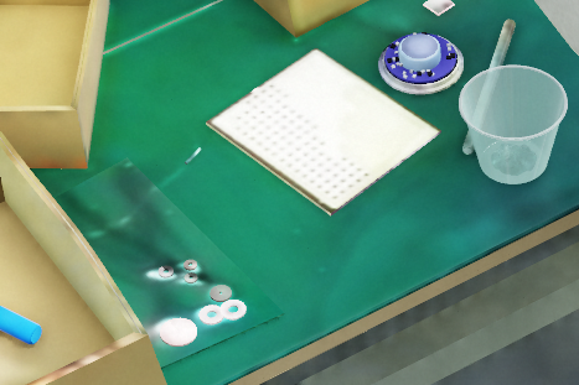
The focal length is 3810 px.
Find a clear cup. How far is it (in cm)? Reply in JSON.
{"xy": [507, 99], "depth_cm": 272.6}
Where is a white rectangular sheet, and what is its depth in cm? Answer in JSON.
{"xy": [322, 114], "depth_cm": 276.1}
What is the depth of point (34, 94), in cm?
278.0
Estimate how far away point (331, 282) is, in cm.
264.0
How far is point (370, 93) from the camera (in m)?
2.777
